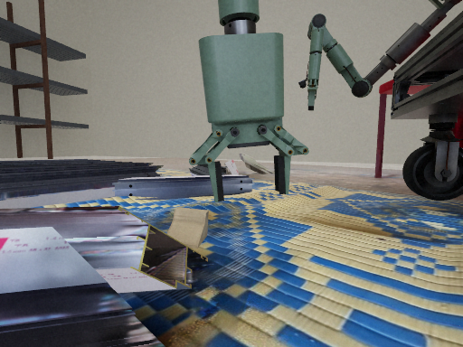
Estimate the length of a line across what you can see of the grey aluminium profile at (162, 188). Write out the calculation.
Real size ~ 6.0 cm
Edges: (162, 177), (162, 199)
Size in the image = 199 - 177 = 22 px
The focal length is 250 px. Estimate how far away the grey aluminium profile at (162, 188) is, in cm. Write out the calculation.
Depth = focal length * real size / size in the image = 250 * 6.0 / 22 = 68.2 cm
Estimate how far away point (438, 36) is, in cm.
48.1
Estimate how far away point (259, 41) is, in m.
0.27
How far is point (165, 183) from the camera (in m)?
0.64
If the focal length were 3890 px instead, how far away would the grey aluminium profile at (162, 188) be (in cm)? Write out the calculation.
Depth = focal length * real size / size in the image = 3890 * 6.0 / 22 = 1060.9 cm
